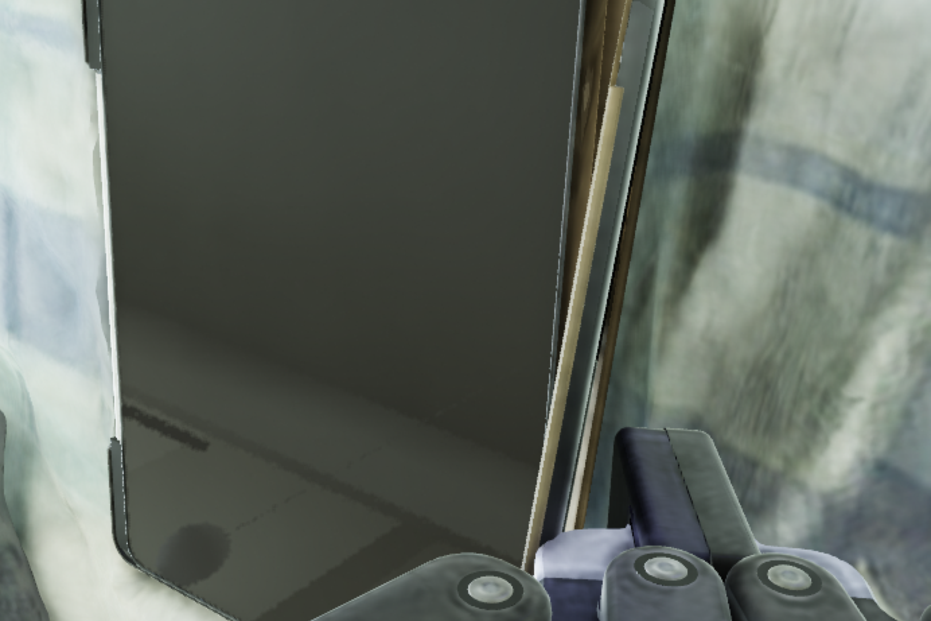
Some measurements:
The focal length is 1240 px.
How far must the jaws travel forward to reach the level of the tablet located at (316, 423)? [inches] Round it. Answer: Approximately 10 inches
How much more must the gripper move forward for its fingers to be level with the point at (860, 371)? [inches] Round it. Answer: Approximately 5 inches
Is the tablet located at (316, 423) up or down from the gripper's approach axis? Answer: Down
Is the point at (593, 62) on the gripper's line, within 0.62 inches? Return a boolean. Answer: False
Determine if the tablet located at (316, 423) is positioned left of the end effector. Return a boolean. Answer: True
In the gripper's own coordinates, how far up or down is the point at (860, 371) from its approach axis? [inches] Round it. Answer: 1 inch down
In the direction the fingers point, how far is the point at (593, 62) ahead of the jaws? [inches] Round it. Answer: Approximately 8 inches
